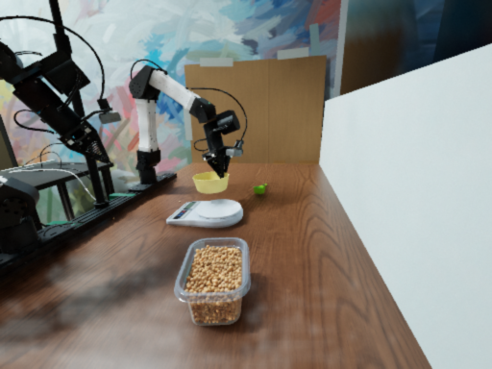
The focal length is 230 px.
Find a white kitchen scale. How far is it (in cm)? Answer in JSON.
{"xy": [213, 218], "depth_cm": 63.6}
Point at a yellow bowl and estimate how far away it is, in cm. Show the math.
Pixel: (210, 184)
Opposite edges: (195, 182), (227, 182)
Apparent size = 227 − 195 = 32 px
Physical size ≈ 10.3 cm
Distance = focal length × physical size / apparent size = 230 × 10.3 / 32 = 74.0 cm
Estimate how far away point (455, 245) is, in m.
0.258
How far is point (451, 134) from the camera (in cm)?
27.3
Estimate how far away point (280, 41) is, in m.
1.246
